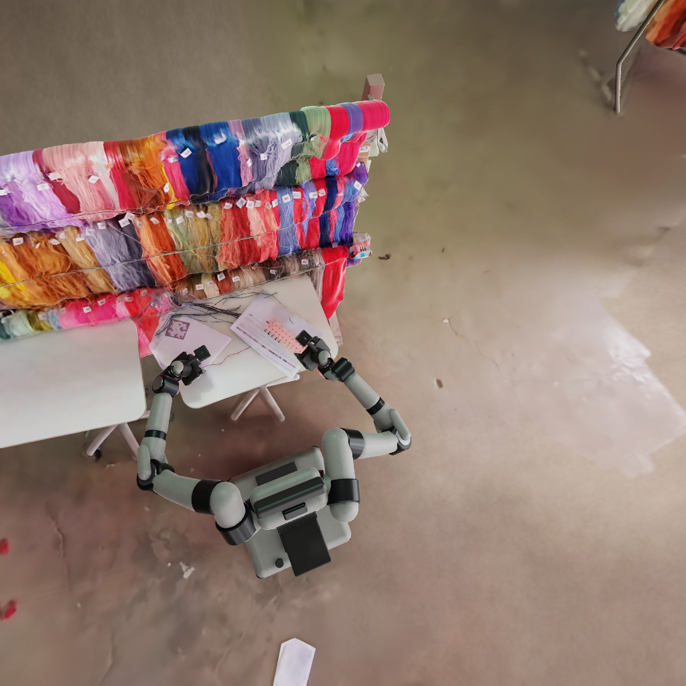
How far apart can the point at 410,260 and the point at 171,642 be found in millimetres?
2332

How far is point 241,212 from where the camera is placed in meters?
1.630

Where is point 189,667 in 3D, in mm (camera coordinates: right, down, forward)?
(-703, 1484, 2387)

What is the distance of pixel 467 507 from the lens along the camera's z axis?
273.7 centimetres

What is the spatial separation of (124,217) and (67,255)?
22.2 cm

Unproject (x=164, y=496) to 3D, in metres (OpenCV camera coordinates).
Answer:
(-0.481, 0.412, 1.405)

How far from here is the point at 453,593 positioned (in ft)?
8.551

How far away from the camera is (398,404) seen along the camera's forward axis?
112.54 inches

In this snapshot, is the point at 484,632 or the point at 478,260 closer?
the point at 484,632

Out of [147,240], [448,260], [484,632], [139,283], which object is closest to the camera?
[147,240]

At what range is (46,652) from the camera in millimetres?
2342

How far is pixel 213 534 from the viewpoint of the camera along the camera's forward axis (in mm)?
2562

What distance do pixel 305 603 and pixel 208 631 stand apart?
1.521ft

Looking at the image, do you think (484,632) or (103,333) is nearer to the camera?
(103,333)

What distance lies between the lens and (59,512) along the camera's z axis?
2.514 meters

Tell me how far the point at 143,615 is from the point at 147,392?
1.057 m

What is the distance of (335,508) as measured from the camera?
4.630 ft
